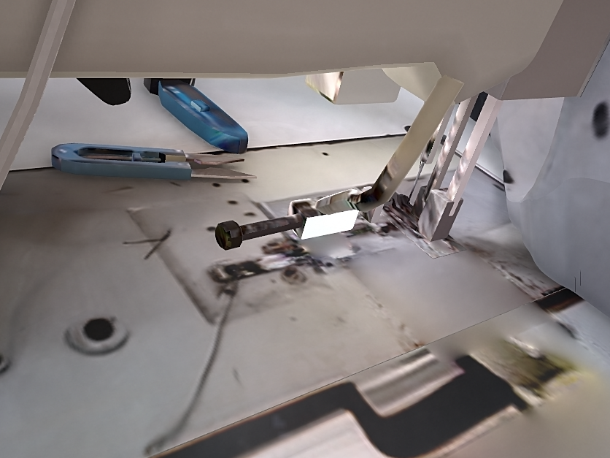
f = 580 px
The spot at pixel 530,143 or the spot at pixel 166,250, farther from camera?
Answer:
The spot at pixel 530,143.
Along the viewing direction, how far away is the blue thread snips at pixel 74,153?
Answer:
Approximately 11.7 inches.
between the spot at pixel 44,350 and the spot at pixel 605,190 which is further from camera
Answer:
The spot at pixel 605,190.
